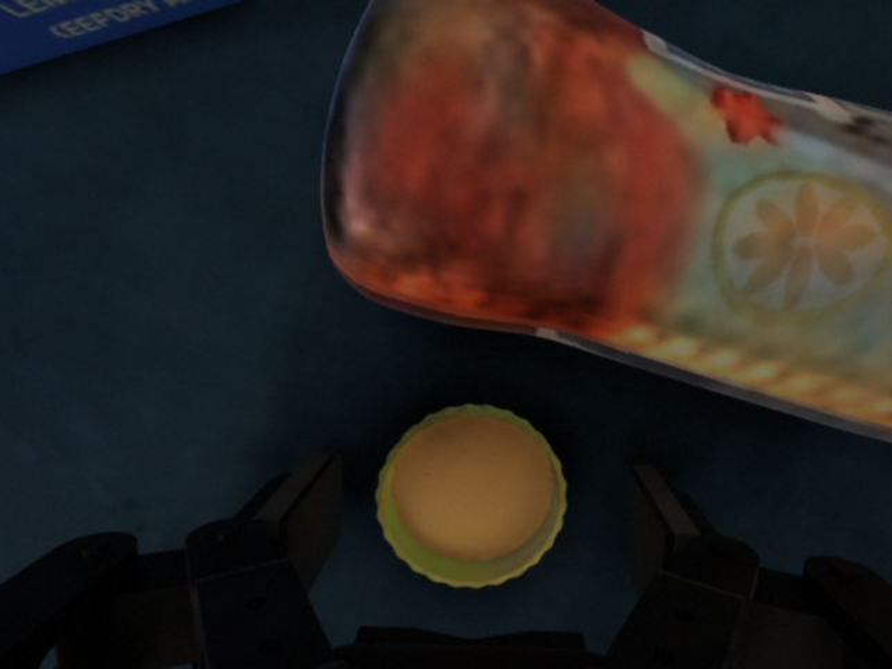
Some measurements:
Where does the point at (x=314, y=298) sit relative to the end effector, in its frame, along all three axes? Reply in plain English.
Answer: 4.2 cm to the left, 4.9 cm up and 1.0 cm forward, gripper frame.
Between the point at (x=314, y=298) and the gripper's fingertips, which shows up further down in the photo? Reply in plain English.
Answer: The gripper's fingertips are further down in the photo.
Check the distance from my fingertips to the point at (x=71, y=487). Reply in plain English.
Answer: My estimate: 10.9 cm.
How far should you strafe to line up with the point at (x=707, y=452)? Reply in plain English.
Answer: 6.1 cm to the right.
